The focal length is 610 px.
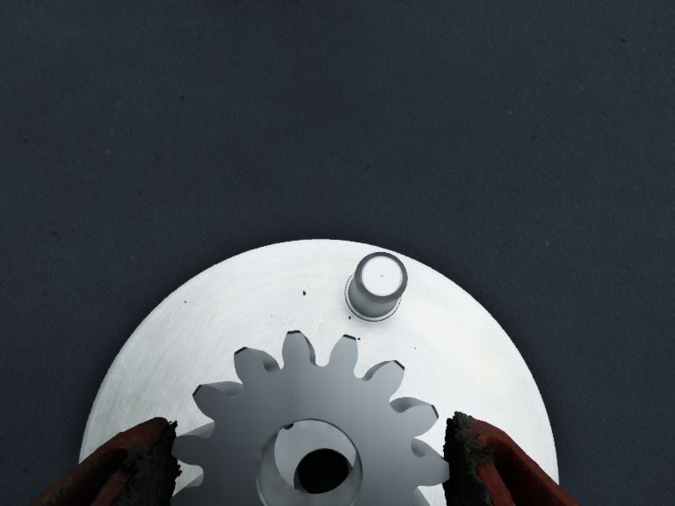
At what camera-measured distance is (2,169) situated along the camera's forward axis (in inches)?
7.91

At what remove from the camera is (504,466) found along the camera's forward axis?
0.090 metres

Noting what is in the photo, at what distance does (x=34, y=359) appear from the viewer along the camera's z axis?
0.611 ft

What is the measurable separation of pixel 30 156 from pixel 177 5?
2.91 inches

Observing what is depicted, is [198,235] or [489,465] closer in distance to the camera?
[489,465]

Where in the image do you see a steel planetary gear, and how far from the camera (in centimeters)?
[352,406], 9.2 centimeters

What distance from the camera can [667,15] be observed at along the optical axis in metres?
0.224

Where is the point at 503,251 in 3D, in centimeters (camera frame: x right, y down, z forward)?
(5.4, 0.0, 20.0)

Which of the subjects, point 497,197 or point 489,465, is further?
point 497,197

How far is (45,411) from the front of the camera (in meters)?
0.183

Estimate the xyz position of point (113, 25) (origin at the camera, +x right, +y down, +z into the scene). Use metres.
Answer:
(-0.079, -0.080, 0.215)

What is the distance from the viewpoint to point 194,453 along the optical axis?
0.297ft

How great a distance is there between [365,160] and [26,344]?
122 mm

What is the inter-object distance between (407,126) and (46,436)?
0.150 m

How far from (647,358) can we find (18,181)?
0.211 meters

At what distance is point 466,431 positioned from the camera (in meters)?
0.093

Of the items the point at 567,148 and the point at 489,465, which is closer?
the point at 489,465

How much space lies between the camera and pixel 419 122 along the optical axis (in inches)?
8.28
